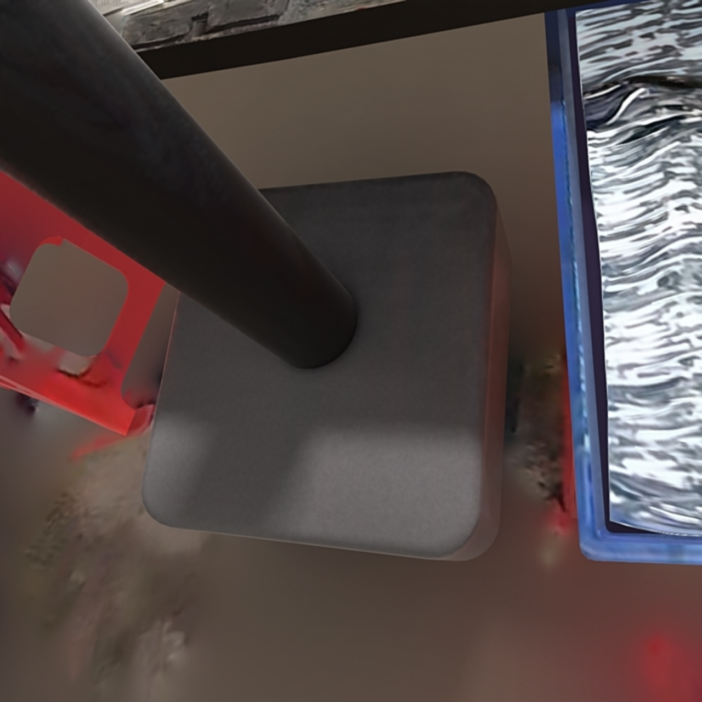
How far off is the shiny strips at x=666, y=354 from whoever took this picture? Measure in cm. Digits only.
50.6
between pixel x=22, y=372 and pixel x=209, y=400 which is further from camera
pixel x=22, y=372
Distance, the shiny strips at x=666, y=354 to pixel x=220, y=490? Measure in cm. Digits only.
58.4
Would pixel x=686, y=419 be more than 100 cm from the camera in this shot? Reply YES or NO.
NO
